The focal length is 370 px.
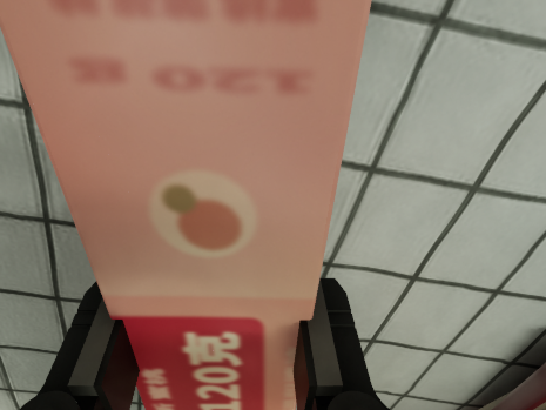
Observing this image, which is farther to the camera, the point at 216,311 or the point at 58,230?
the point at 58,230

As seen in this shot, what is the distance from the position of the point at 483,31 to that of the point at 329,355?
9.4 cm

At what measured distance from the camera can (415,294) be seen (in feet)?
0.56

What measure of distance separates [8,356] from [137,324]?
0.17m

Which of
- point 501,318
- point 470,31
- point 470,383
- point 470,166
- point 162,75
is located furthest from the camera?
point 470,383

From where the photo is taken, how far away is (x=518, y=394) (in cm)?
20.9

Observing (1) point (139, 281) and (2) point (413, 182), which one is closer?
(1) point (139, 281)

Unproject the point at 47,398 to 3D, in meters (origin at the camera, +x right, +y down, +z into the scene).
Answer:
(-0.042, 0.036, 0.067)

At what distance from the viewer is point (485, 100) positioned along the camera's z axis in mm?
117

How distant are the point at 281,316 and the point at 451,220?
0.09 metres

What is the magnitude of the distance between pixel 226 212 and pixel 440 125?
8.8cm

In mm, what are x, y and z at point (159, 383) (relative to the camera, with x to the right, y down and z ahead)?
(-31, 49, 100)

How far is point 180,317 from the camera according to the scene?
0.08m

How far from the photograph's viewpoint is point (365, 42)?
105 millimetres

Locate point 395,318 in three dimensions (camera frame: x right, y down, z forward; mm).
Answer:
(58, 54, 182)

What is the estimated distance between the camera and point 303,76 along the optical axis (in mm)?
52

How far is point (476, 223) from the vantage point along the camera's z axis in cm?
14.7

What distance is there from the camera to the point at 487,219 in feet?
0.48

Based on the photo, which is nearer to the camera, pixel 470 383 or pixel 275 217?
pixel 275 217

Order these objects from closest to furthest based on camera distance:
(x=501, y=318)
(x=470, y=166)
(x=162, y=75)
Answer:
(x=162, y=75)
(x=470, y=166)
(x=501, y=318)

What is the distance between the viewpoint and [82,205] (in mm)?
63

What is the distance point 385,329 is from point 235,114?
0.16 m

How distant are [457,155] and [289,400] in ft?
0.31
